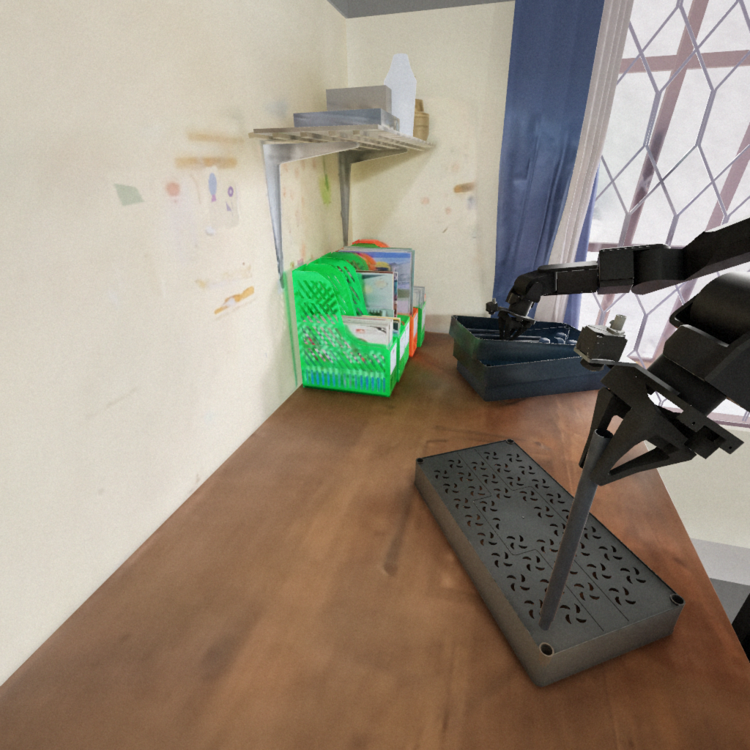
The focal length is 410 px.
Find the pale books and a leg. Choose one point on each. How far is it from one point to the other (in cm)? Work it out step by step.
Pale books: pixel (372, 334), depth ≈ 109.7 cm
Leg: pixel (595, 452), depth ≈ 36.9 cm
Offset across the image ≈ 27.0 cm
Depth offset = 109.7 - 36.9 = 72.8 cm
Distance = √(offset across the image² + depth offset²) = √(27.0² + 72.8²) = 77.6 cm
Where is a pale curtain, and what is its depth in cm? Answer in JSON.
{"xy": [599, 108], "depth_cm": 115.3}
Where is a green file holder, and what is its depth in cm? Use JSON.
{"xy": [343, 263], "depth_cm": 121.9}
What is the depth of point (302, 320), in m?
1.161
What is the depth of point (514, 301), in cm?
116.9
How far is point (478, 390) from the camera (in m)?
1.165
